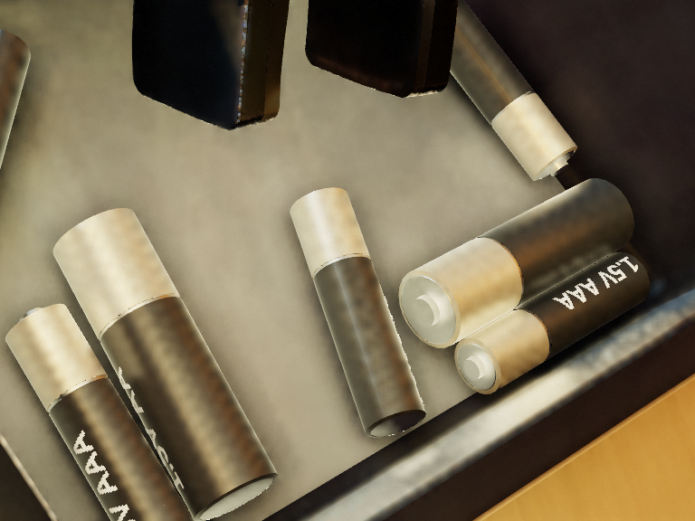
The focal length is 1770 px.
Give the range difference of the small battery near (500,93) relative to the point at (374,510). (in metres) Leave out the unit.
0.100
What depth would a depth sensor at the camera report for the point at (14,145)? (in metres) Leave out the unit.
0.286
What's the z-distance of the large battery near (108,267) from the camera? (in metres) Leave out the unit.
0.267
